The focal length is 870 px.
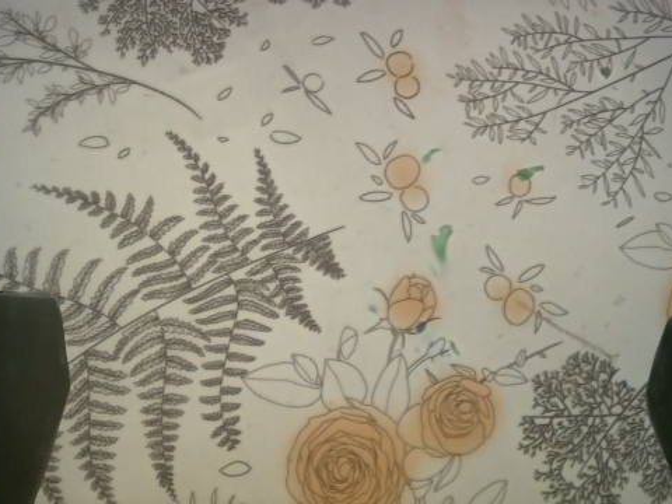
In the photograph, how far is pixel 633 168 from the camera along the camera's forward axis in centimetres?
31.7

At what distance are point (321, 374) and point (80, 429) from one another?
0.247ft

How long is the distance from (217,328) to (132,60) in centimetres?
8.7

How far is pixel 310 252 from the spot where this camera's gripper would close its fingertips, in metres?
0.202

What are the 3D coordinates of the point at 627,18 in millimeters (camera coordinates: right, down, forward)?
(107, -85, 322)

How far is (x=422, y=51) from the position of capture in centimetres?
29.9

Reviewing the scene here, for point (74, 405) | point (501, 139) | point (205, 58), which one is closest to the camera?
point (74, 405)

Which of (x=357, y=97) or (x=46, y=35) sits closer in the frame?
(x=46, y=35)

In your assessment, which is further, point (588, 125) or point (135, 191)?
point (588, 125)

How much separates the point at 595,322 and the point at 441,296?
58 millimetres

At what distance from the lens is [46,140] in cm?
26.2

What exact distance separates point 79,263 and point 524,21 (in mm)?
174

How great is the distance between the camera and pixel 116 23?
0.271m

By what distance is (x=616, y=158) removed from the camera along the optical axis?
0.316 meters

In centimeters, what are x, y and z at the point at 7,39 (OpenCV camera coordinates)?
(-9.9, -6.4, 26.2)

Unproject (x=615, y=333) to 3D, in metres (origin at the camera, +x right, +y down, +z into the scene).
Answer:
(0.098, 0.029, 0.309)

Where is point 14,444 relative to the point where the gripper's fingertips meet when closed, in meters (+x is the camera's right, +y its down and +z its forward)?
(-0.028, 0.013, -0.008)

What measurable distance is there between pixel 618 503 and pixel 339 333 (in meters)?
0.115

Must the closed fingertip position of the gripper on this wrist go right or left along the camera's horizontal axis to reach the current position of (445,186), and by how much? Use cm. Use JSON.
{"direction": "right", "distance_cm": 3.5}

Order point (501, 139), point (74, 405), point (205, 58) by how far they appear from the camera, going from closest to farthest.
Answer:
point (74, 405)
point (205, 58)
point (501, 139)

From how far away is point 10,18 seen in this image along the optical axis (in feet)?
0.861

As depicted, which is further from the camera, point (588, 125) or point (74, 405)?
point (588, 125)

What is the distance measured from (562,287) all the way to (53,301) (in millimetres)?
248

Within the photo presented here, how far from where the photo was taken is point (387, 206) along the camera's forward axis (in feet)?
0.951

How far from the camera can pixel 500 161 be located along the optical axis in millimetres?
303

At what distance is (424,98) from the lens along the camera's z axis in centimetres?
29.7

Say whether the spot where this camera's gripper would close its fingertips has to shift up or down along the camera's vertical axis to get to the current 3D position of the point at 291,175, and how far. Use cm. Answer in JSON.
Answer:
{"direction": "up", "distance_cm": 2.7}
